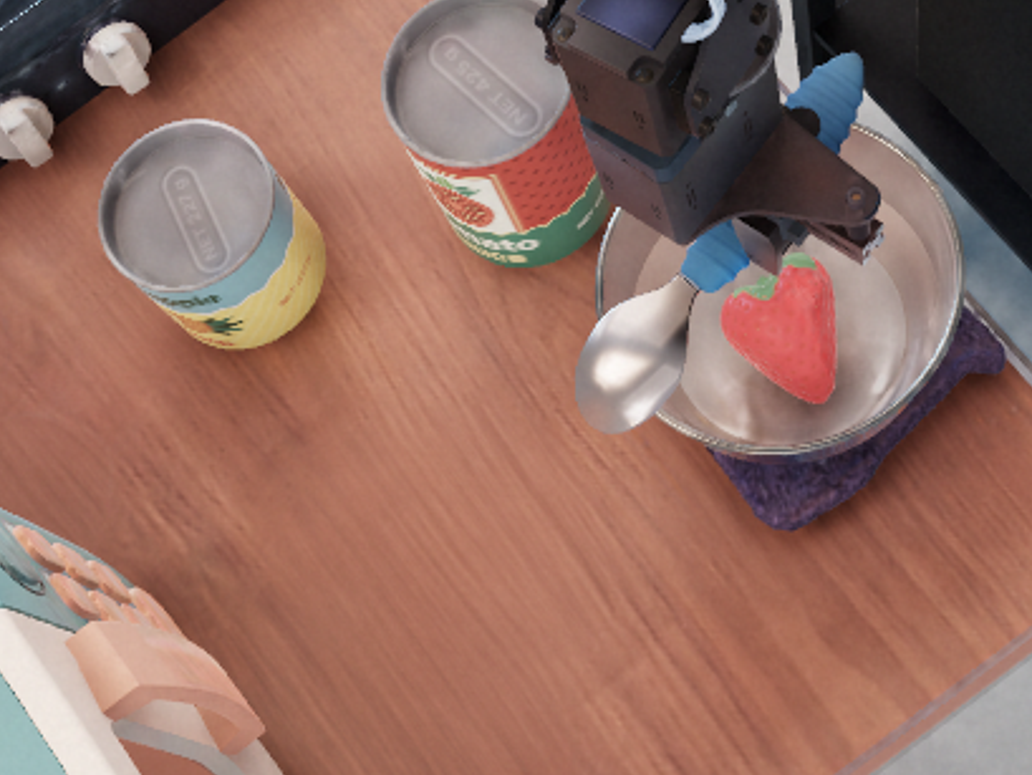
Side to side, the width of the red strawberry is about 3.3 cm.
